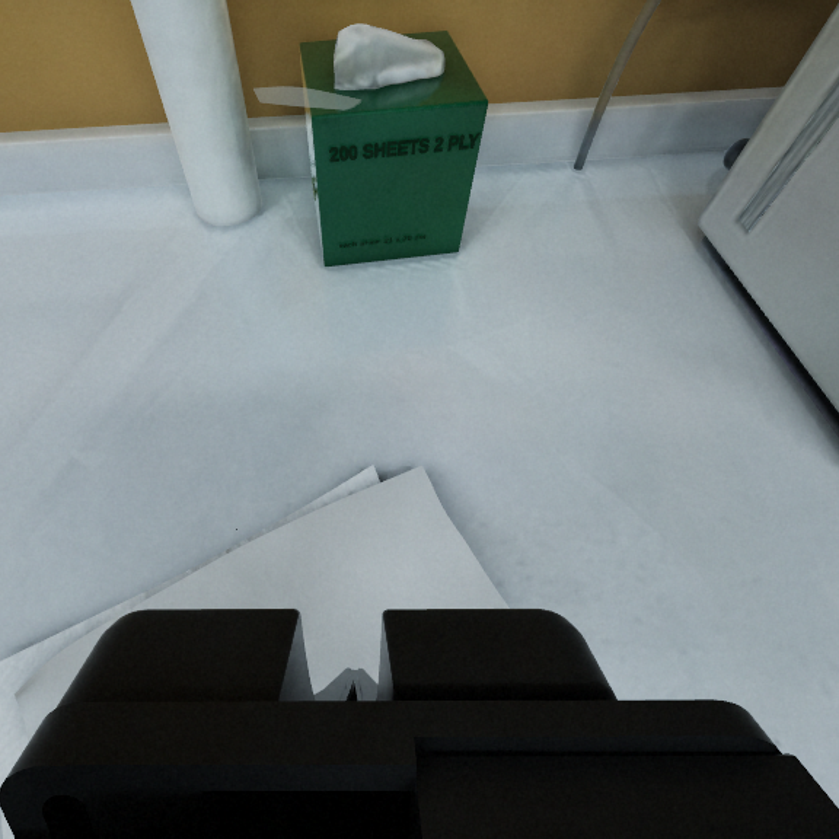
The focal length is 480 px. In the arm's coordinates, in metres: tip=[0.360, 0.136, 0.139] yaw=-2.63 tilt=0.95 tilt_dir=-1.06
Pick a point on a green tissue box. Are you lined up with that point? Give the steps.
Green tissue box: at (361, 144)
Where the gripper would land if lowered straight down: (358, 694)
Error right in the picture: about 0.006 m
Error up in the picture: about 0.313 m
Picture right, in the arm's axes = (cos(yaw), sin(yaw)) = (cos(-2.63), sin(-2.63)) = (-0.872, -0.490)
Picture up, in the arm's axes = (-sin(yaw), cos(yaw)) = (0.490, -0.872)
Move = error right * picture right + error up * picture up = 0.006 * (-0.872, -0.490) + 0.313 * (0.490, -0.872) = (0.148, -0.276) m
Target = tip + move = (0.360, 0.136) + (0.148, -0.276) = (0.508, -0.140) m
Distance to move = sqrt(0.148^2 + (-0.276)^2) = 0.313 m
Lined up (within 0.02 m)? 0.313 >= 0.02, so no
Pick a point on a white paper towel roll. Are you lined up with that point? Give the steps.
White paper towel roll: at (190, 32)
Where the gripper would land if lowered straight down: (358, 694)
Error right in the picture: about -0.104 m
Error up in the picture: about 0.367 m
Picture right, in the arm's axes = (cos(yaw), sin(yaw)) = (cos(-2.63), sin(-2.63)) = (-0.872, -0.490)
Picture up, in the arm's axes = (-sin(yaw), cos(yaw)) = (0.490, -0.872)
Move = error right * picture right + error up * picture up = -0.104 * (-0.872, -0.490) + 0.367 * (0.490, -0.872) = (0.271, -0.269) m
Target = tip + move = (0.360, 0.136) + (0.271, -0.269) = (0.631, -0.133) m
Distance to move = sqrt(0.271^2 + (-0.269)^2) = 0.382 m
Lined up (within 0.02 m)? 0.382 >= 0.02, so no
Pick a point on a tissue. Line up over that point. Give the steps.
Tissue: at (420, 58)
Where the gripper would land if lowered straight down: (358, 694)
Error right in the picture: about 0.044 m
Error up in the picture: about 0.355 m
Picture right, in the arm's axes = (cos(yaw), sin(yaw)) = (cos(-2.63), sin(-2.63)) = (-0.872, -0.490)
Picture up, in the arm's axes = (-sin(yaw), cos(yaw)) = (0.490, -0.872)
Move = error right * picture right + error up * picture up = 0.044 * (-0.872, -0.490) + 0.355 * (0.490, -0.872) = (0.136, -0.331) m
Target = tip + move = (0.360, 0.136) + (0.136, -0.331) = (0.496, -0.195) m
Distance to move = sqrt(0.136^2 + (-0.331)^2) = 0.358 m
Lined up before moving (within 0.02 m)? 0.358 >= 0.02, so no
